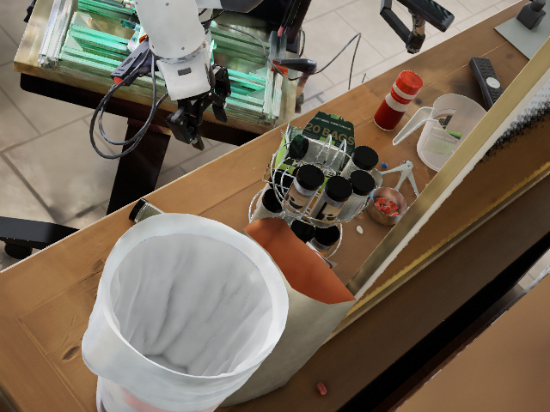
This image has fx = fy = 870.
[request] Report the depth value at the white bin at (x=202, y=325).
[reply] 129 centimetres
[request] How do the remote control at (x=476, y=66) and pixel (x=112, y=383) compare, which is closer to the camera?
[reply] Pixel (x=112, y=383)
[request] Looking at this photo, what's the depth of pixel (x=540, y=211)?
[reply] 185 centimetres
